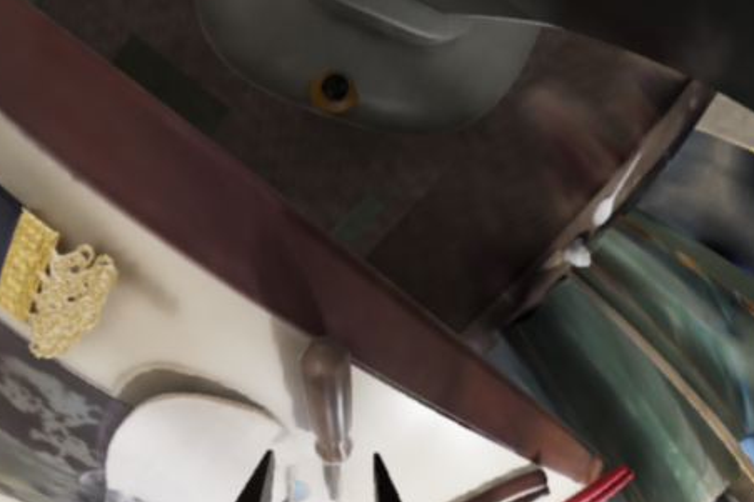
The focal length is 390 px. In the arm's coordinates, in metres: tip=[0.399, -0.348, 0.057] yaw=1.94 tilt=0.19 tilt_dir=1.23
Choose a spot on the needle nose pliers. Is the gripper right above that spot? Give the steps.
Needle nose pliers: at (507, 496)
Where the gripper would land: (320, 417)
Error right in the image ~ 0.109 m
Error up in the image ~ -0.113 m
Image right, in the arm's axes = (cos(yaw), sin(yaw)) = (cos(1.94), sin(1.94)) = (-0.361, 0.933)
Image up, in the arm's axes = (-sin(yaw), cos(yaw)) = (-0.933, -0.361)
Move = error right * image right + error up * image up = 0.109 * (-0.361, 0.933) + (-0.113) * (-0.933, -0.361) = (0.066, 0.142) m
New position = tip + move = (0.399, -0.348) + (0.066, 0.142) = (0.465, -0.206) m
Distance to move = sqrt(0.066**2 + 0.142**2) = 0.157 m
Lined up (within 0.02 m)? 0.157 >= 0.02, so no
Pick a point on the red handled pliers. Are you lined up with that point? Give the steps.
Red handled pliers: at (583, 499)
Where the gripper would land: (320, 417)
Error right in the image ~ 0.211 m
Error up in the image ~ -0.187 m
Image right, in the arm's axes = (cos(yaw), sin(yaw)) = (cos(1.94), sin(1.94)) = (-0.361, 0.933)
Image up, in the arm's axes = (-sin(yaw), cos(yaw)) = (-0.933, -0.361)
Move = error right * image right + error up * image up = 0.211 * (-0.361, 0.933) + (-0.187) * (-0.933, -0.361) = (0.098, 0.264) m
New position = tip + move = (0.399, -0.348) + (0.098, 0.264) = (0.497, -0.084) m
Distance to move = sqrt(0.098**2 + 0.264**2) = 0.282 m
Lined up (within 0.02 m)? 0.282 >= 0.02, so no
